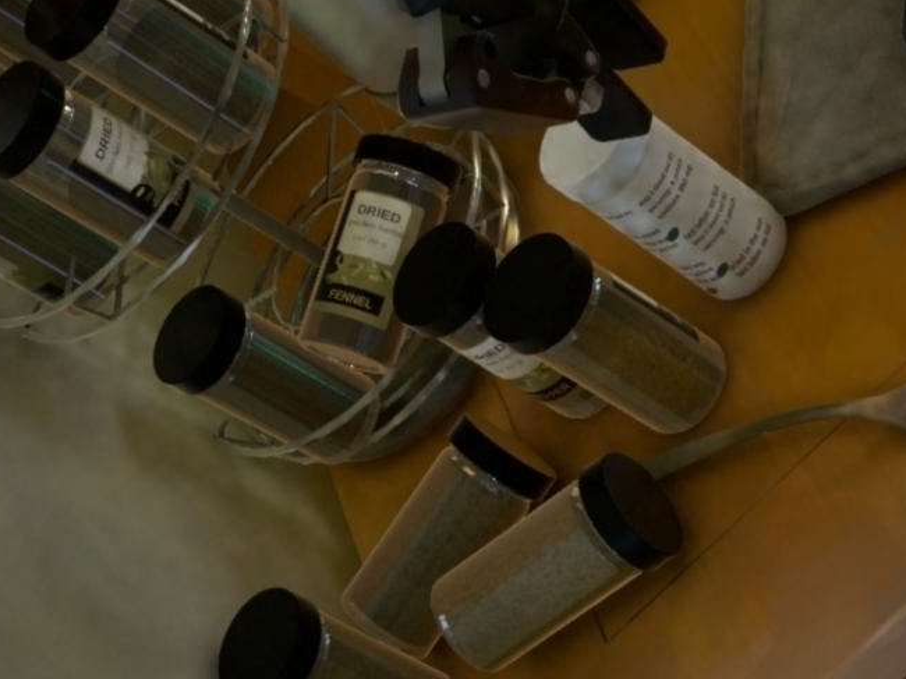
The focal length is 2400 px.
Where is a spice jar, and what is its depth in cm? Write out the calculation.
Position in the image: (506, 604)
Edges: (496, 537), (560, 628)
Apparent size = √((560 - 496)² + (628 - 537)²) = 111 px
Physical size ≈ 3.9 cm
Distance = focal length × physical size / apparent size = 2400 × 3.9 / 111 = 84.3 cm
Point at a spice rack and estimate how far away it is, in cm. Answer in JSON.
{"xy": [301, 300], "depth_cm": 105.2}
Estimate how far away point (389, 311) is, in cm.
92.8
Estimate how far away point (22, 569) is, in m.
0.816
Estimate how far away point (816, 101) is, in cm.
89.2
